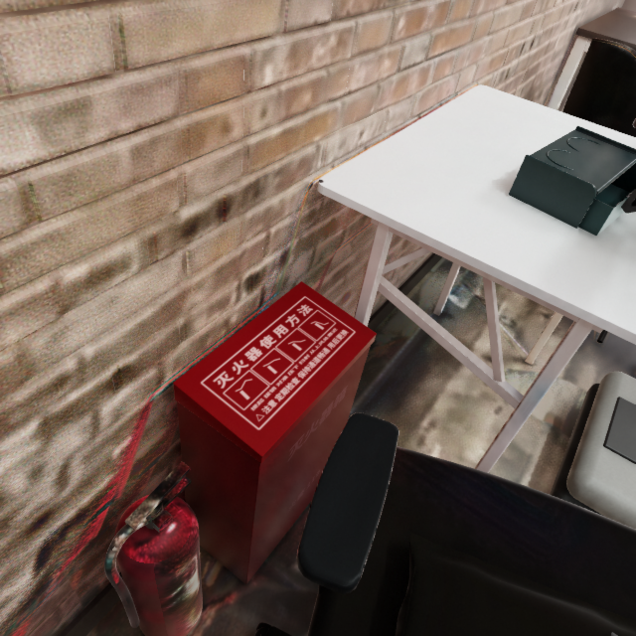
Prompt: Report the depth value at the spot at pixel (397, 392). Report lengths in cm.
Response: 155.9

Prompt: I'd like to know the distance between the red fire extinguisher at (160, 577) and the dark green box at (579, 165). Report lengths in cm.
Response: 98.1

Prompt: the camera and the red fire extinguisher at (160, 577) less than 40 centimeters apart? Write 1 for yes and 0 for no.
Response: 0

